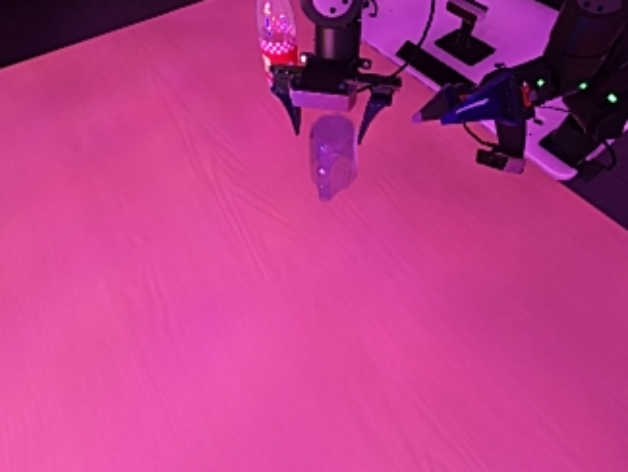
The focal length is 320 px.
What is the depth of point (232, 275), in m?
0.441
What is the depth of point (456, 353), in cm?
38.7
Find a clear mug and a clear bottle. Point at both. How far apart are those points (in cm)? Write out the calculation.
Clear mug: pixel (325, 173), depth ≈ 43.7 cm
Clear bottle: pixel (281, 18), depth ≈ 49.3 cm
Offset across the image ≈ 25.1 cm
Depth offset = 49.3 − 43.7 = 5.6 cm
Straight-line distance = √(offset across the image² + depth offset²) = √(25.1² + 5.6²) = 25.7 cm
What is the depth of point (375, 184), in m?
0.522
